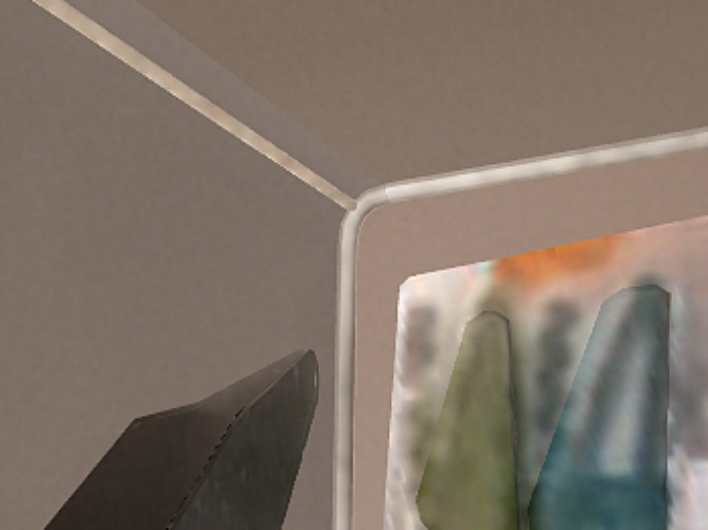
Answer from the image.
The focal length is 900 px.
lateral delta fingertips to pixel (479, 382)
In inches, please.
Probably 0.6in to the left.

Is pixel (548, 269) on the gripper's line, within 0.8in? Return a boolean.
true

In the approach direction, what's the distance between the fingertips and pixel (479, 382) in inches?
Looks like 0.3in.

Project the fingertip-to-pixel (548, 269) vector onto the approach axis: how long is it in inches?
Pixel (548, 269) is 0.7in ahead.

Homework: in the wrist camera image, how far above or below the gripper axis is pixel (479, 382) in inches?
Roughly 0.4in down.

